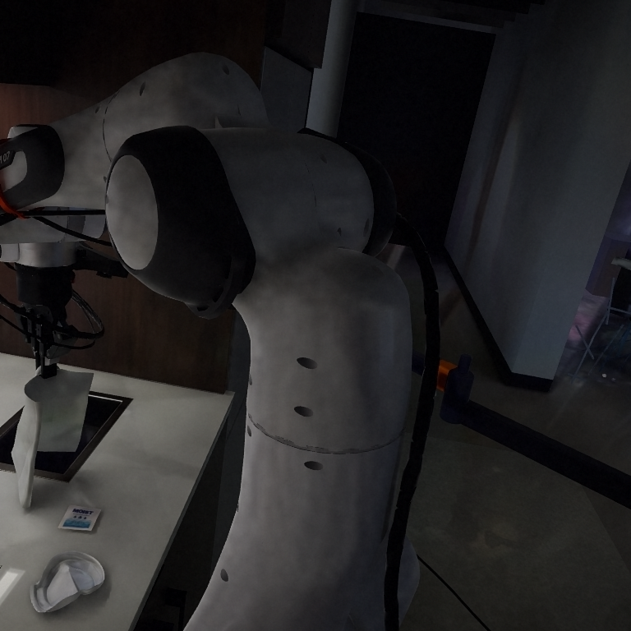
| farther target (the small white blue sachet @ (79, 519), the spot at (56, 197)) | The small white blue sachet @ (79, 519) |
| the small white blue sachet @ (79, 519) distance from the white napkin @ (55, 409) | 17.4cm |
| camera distance the crumpled white cup @ (72, 572) minus the spot at (337, 239) | 39.6cm |
| camera-to-white napkin @ (55, 409) distance | 88.4cm |
| viewer distance to the spot at (163, 47) | 104.4cm |
| measured depth of the spot at (619, 488) | 74.5cm |
| the spot at (237, 569) distance to camera | 37.6cm |
| the spot at (28, 11) range from camera | 97.1cm |
